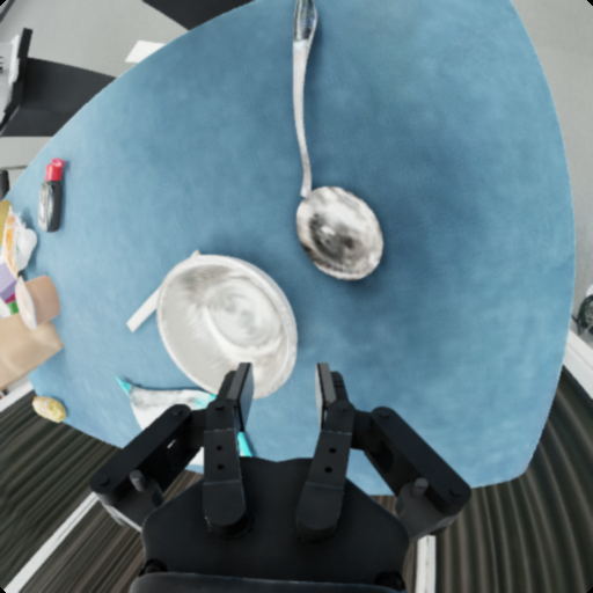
What distance along the pointing axis separates the jaws from the black bottle at x=48, y=193, in centimetres? No need to be exact.
Moving straight along its axis, the tool tip reaches the level of the black bottle at x=48, y=193 after 17 cm.

Lining up with the black bottle at x=48, y=193 — what's the left/right and up/down move for the gripper, in centimetres? No need to be exact.
In the plane normal to the approach direction, the tool must move to align with the black bottle at x=48, y=193 by 34 cm left and 15 cm up.

Looking at the fingertips, which is closer: the point at x=518, y=207 or the silver ladle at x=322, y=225?
Of the point at x=518, y=207 and the silver ladle, the one closer to the gripper's fingertips is the silver ladle.

